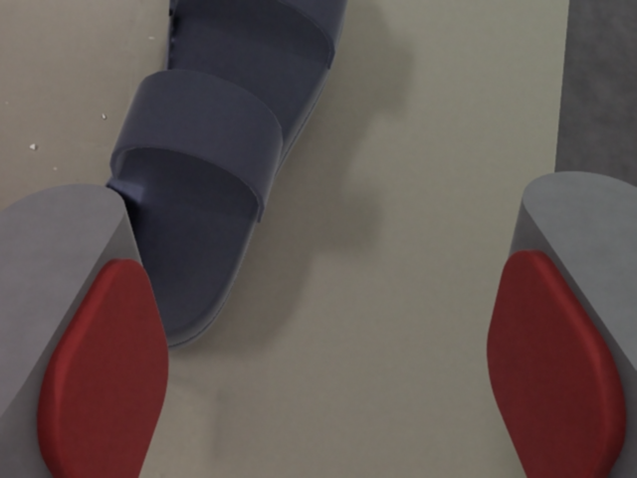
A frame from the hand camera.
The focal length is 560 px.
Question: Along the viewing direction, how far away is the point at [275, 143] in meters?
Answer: about 0.264 metres

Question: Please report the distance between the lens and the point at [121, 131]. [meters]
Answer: about 0.248 metres

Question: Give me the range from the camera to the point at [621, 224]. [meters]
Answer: about 0.077 metres

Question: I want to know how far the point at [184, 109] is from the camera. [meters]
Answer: about 0.233 metres

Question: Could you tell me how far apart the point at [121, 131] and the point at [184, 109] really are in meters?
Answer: about 0.035 metres

